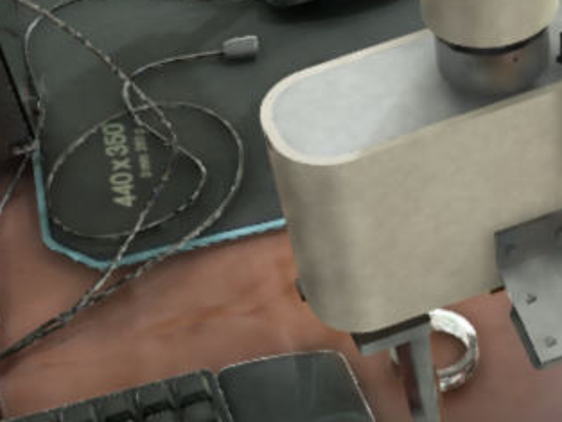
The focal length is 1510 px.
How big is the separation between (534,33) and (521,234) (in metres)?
0.08

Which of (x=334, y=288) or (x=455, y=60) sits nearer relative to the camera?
(x=455, y=60)

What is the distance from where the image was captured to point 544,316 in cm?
50.6

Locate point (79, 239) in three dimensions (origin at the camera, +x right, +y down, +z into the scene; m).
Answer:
(-0.115, 0.016, 0.861)

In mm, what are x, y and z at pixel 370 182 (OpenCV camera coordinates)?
(28, -9, 469)

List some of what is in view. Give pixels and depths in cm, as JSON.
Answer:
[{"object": "shiny ring", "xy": [439, 320], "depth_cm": 77.6}]

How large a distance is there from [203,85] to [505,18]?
19.90 inches

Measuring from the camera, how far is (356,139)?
46.7 cm

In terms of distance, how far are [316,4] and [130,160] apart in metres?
0.17

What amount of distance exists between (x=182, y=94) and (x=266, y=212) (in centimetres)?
12.2

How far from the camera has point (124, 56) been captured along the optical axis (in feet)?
3.18

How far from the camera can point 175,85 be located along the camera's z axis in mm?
944

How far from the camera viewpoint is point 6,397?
2.591ft

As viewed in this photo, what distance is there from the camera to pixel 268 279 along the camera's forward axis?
0.82 metres

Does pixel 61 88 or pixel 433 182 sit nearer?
pixel 433 182

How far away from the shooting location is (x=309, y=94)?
48.6 cm

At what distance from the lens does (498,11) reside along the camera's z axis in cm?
44.6

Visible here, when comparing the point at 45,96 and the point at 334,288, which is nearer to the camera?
the point at 334,288
